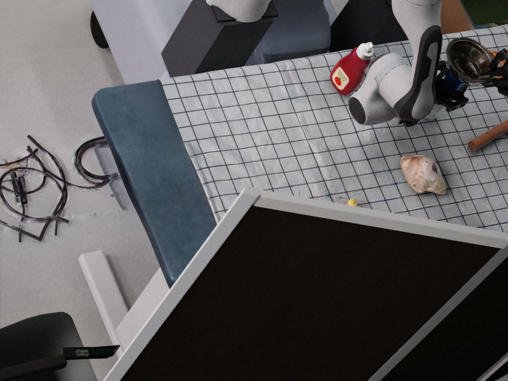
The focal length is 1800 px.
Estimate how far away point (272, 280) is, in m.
3.06
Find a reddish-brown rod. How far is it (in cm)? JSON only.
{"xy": [496, 134], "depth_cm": 449.2}
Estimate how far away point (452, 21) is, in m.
5.11
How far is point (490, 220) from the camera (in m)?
4.37
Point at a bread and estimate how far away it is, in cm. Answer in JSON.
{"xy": [423, 175], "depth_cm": 432.1}
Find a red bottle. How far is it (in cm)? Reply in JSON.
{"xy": [354, 73], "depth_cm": 432.1}
